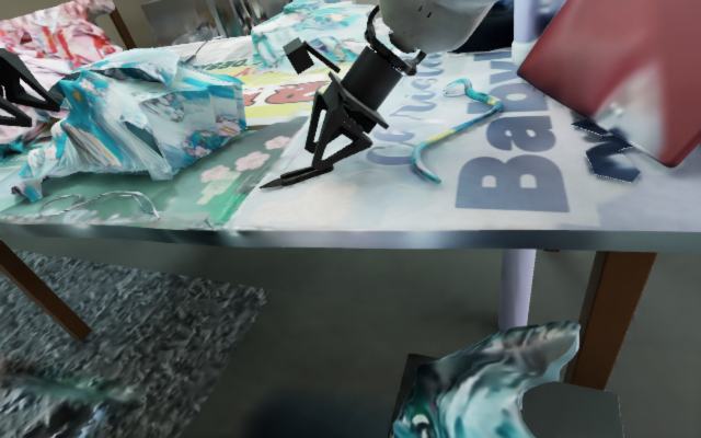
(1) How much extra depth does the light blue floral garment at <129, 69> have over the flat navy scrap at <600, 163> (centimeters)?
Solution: 13.6
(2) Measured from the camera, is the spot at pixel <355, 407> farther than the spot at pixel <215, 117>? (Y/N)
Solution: Y
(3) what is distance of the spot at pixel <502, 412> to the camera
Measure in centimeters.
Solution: 45.6
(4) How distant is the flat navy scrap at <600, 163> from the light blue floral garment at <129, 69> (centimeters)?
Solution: 62.1
